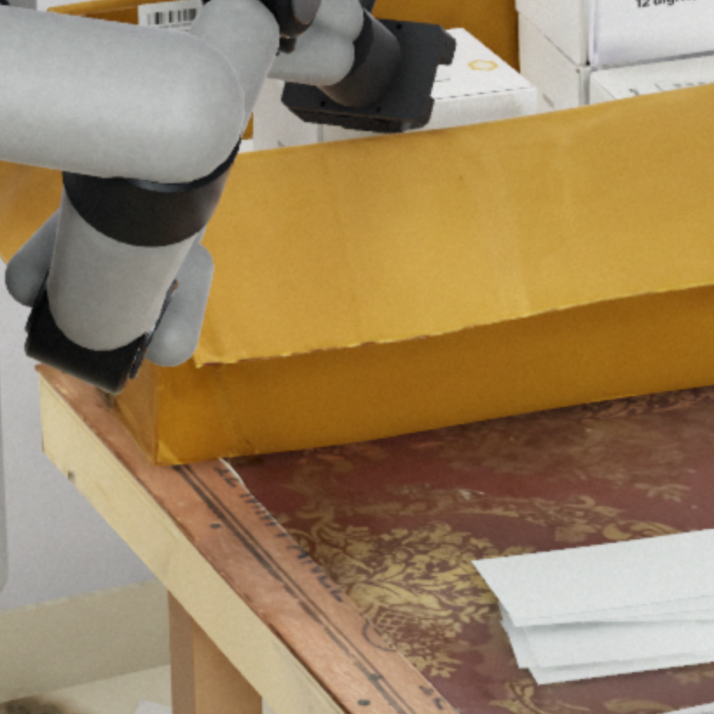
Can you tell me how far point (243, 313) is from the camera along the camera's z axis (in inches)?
125.97

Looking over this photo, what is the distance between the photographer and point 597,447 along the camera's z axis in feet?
10.95

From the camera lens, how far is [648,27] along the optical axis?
3451 mm

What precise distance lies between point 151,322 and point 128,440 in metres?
0.49

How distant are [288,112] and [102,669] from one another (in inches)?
60.43

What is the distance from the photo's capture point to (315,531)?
10.577 feet

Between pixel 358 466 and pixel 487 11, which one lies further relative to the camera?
pixel 487 11

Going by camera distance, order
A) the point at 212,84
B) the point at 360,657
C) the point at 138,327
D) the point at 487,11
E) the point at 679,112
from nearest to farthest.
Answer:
the point at 212,84 < the point at 138,327 < the point at 360,657 < the point at 679,112 < the point at 487,11

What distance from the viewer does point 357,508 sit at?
3.25 meters

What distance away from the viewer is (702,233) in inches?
129.35

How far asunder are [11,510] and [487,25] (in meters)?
1.28

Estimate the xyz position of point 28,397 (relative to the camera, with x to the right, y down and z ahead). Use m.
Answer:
(-0.304, 0.037, 4.677)

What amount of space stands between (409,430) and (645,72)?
0.992ft

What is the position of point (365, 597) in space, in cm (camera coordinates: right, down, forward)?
(0.5, 15.0, 313.8)

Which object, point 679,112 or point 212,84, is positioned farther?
point 679,112

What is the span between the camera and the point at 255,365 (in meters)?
3.28

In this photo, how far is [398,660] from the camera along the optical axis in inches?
120.55
